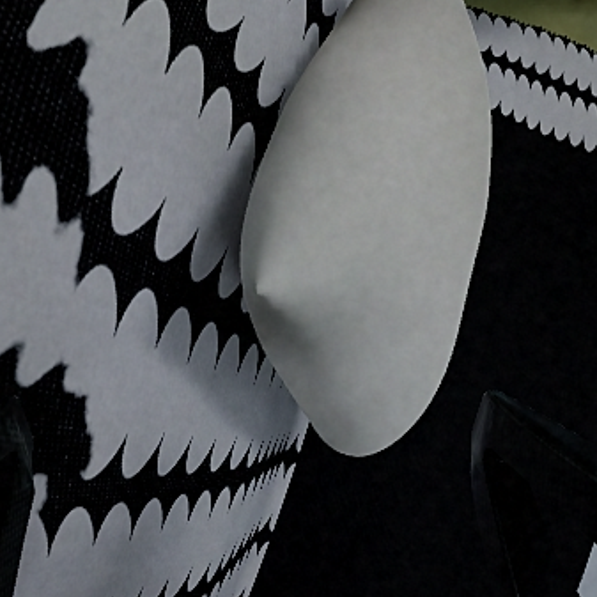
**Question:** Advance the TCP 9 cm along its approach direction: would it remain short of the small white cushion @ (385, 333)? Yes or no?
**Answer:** no

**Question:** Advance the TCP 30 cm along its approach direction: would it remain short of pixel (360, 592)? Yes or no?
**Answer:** no

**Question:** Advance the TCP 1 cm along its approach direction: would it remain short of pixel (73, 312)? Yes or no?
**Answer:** yes

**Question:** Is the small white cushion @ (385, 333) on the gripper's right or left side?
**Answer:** I'm going with right.

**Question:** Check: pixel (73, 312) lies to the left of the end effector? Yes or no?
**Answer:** yes

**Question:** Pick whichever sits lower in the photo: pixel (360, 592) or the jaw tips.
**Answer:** Pixel (360, 592) is lower in the photo.

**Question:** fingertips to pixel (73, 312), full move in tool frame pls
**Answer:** It's 1.7 in to the left, 0.4 in up and 1.1 in forward in the gripper's frame.

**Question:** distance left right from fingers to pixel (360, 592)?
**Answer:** 3.1 in to the right.

